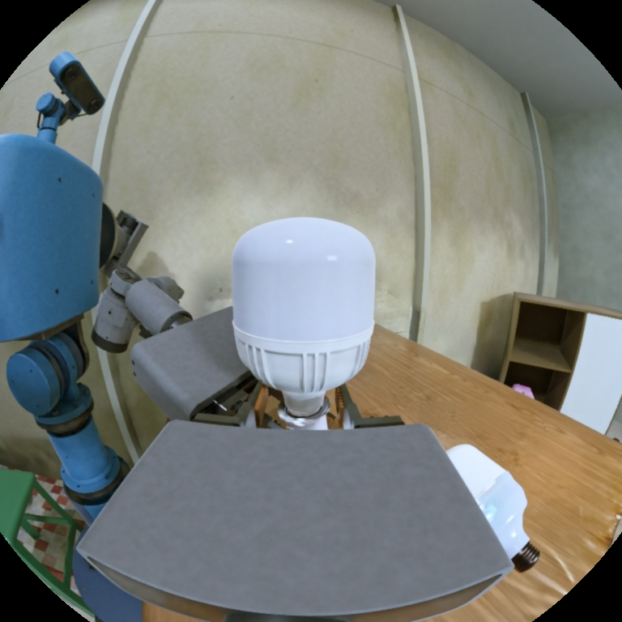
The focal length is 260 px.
Could you figure out which of the large white led bulb at column 315, row 336 and the spot at column 133, row 108 is farther away?
Answer: the spot at column 133, row 108
If you measured straight from the large white led bulb at column 315, row 336 to the spot at column 133, row 108 with a ruler, what would you get (cm)?
Answer: 107.2 cm
What distance is the spot at column 475, row 294 from the camera at (cm)?
Answer: 123.5 cm
What's the camera depth reading for the spot at column 61, row 321 (cm)?
Answer: 22.7 cm
Estimate depth: the spot at column 296, row 387. (Unit: cm)
Answer: 15.0 cm
Give me the range from the camera to the spot at column 530, row 500. (Unit: cm)
Answer: 18.3 cm
I'm wondering how far the spot at column 296, row 387 is from the spot at column 475, row 294. (Unit: cm)
Answer: 141.8 cm
